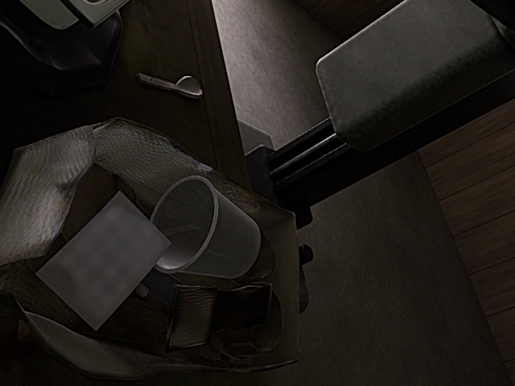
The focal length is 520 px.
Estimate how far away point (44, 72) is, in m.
0.488
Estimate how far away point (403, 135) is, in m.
0.909
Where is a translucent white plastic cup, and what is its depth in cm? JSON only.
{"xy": [231, 238], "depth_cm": 44.0}
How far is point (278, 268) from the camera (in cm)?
58.4
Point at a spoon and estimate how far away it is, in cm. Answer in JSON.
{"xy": [181, 86], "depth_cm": 67.1}
